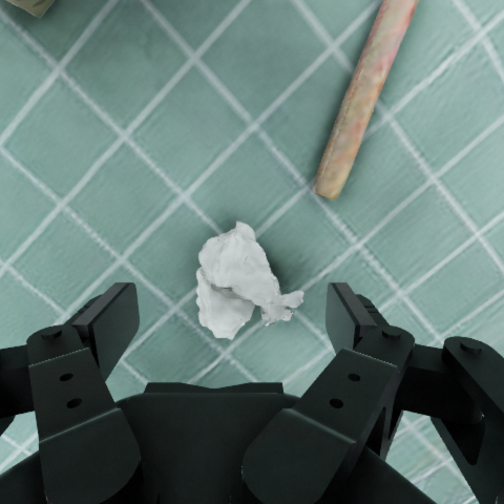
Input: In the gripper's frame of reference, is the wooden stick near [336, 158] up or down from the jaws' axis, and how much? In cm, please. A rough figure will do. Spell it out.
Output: up: six centimetres
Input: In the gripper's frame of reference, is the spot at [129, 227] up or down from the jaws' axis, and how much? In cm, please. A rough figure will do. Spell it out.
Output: up: two centimetres
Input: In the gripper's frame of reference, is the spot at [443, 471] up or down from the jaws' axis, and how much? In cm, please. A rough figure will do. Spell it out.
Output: down: fourteen centimetres
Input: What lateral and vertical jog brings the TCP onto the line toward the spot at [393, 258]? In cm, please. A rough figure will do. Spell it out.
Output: right: eight centimetres, up: one centimetre
